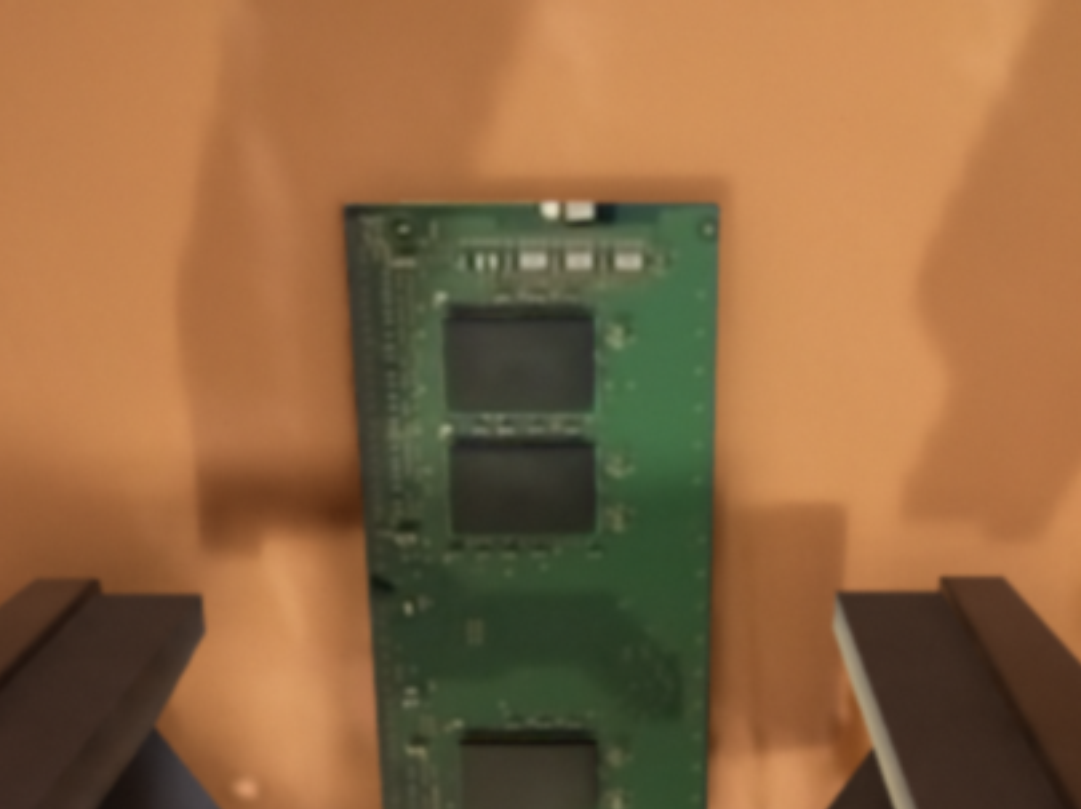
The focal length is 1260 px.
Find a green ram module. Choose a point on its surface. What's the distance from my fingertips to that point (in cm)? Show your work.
Where the fingertips would meet: at (523, 714), depth ≈ 9.3 cm
Green ram module: at (529, 596), depth ≈ 10.5 cm
Ahead = object depth − fingertip depth = 10.5 − 9.3 = 1.2 cm
Right of the fingertips ≈ 0.0 cm
Down from the fingertips ≈ -0.7 cm
Distance = √(ahead² + right² + down²) = √(1.2² + 0.0² + (-0.7)²) = 1.4 cm
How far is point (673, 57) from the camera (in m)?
0.09
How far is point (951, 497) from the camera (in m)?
0.10
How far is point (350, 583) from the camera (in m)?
0.11
